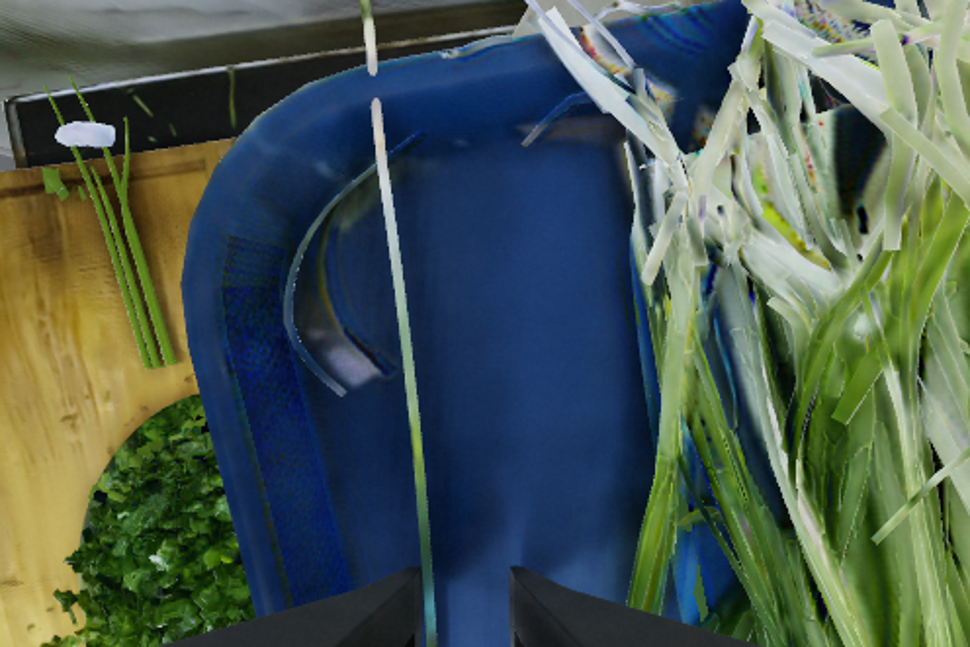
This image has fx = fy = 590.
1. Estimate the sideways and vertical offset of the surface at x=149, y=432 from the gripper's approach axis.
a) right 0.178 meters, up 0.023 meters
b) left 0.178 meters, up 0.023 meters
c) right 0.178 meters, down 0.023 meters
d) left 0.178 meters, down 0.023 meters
d
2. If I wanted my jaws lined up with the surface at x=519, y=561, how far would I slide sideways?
right 0.012 meters
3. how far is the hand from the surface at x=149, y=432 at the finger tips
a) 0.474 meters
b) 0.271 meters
b
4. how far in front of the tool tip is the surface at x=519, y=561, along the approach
0.008 meters
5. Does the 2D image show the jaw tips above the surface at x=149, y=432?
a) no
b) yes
a
